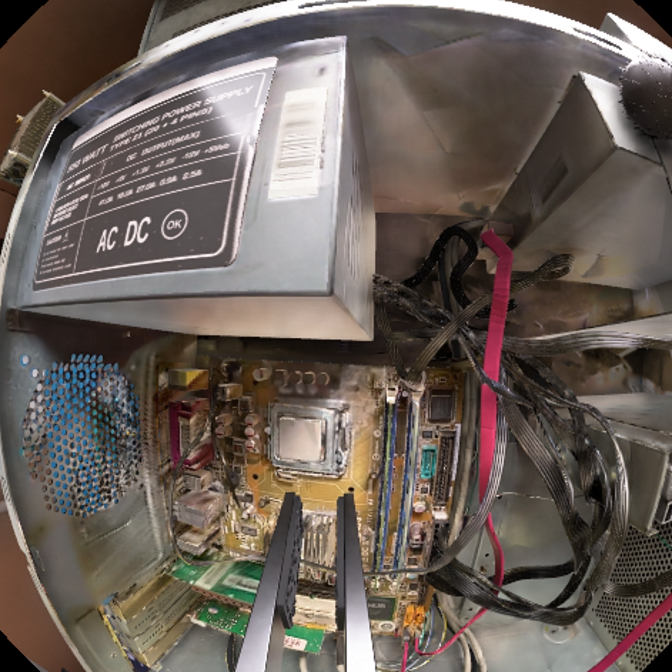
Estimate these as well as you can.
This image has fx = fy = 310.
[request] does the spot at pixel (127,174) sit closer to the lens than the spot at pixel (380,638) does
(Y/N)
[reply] Y.
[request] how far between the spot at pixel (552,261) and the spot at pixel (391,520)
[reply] About 19.2 centimetres.
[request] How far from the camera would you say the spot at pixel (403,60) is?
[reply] About 8.0 centimetres.
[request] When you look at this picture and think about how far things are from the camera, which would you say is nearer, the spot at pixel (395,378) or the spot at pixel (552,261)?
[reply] The spot at pixel (552,261).
